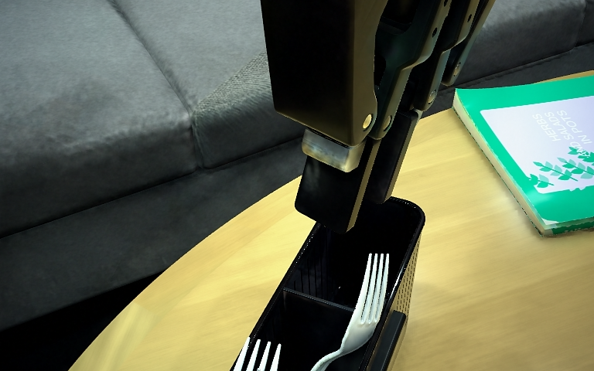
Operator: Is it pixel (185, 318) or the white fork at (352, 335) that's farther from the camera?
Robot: pixel (185, 318)
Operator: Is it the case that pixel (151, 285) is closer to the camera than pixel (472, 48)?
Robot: yep
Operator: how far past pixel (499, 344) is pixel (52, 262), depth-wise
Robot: 17.3 in
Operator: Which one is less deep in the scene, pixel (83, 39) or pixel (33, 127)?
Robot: pixel (33, 127)
